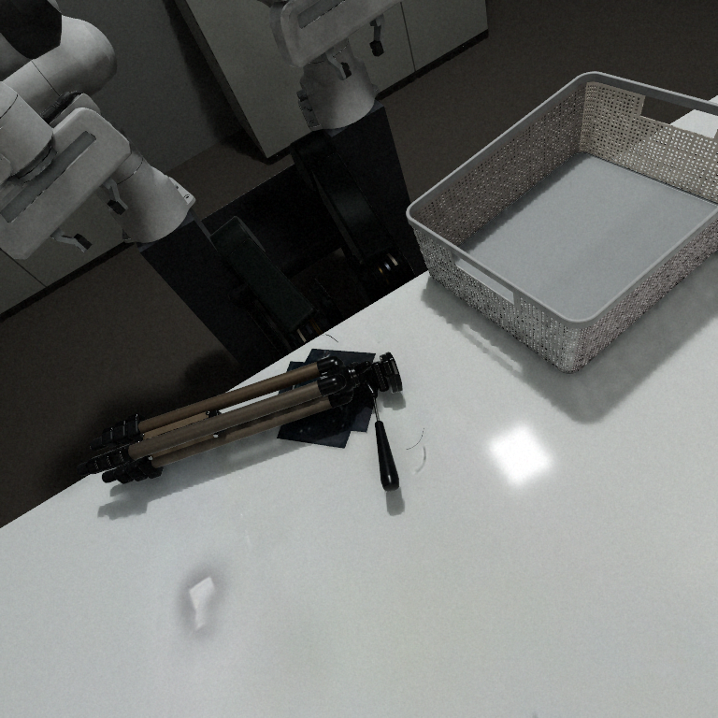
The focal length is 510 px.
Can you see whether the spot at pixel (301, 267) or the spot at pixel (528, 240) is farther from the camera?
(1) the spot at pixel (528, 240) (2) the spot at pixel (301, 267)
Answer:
2
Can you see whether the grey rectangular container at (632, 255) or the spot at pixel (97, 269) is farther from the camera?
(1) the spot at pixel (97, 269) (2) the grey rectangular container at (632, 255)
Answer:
1
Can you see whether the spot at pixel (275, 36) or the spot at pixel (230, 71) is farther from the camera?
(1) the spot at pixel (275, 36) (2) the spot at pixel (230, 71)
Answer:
2
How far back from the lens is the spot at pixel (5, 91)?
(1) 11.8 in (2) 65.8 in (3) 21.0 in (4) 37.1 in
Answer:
3
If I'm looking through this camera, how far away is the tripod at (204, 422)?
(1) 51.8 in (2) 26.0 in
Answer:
2
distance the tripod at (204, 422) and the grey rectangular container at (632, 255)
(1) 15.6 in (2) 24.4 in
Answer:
2
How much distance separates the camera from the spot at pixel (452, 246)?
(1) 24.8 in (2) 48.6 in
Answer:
1
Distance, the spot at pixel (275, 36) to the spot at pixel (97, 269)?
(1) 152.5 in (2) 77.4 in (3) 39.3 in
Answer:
2
